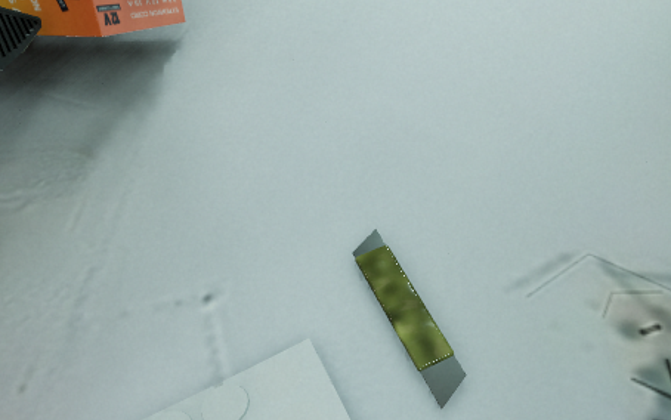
> Work out whether the point at (67, 305) or the point at (198, 0) is the more distant one.
a: the point at (67, 305) b: the point at (198, 0)
b: the point at (198, 0)
> Work out whether the point at (65, 268) or the point at (334, 346) is the more distant one.
a: the point at (334, 346) b: the point at (65, 268)
b: the point at (65, 268)
> Work out whether the point at (197, 33) or the olive green cutter blade at pixel (408, 323) is the more distant one.
a: the point at (197, 33) b: the olive green cutter blade at pixel (408, 323)
a: the point at (197, 33)
> The point at (627, 17) closer than 20 inches to the lens?
a: Yes b: No
a: Yes
> What is the depth value of the point at (634, 25)?
a: 15.4 inches b: 126.7 inches c: 31.1 inches d: 62.8 inches
a: 15.4 inches
> dist the point at (65, 268) to the olive green cutter blade at pixel (408, 323)?
a: 4.1 inches b: 6.8 inches c: 2.5 inches d: 11.3 inches
b: 6.8 inches
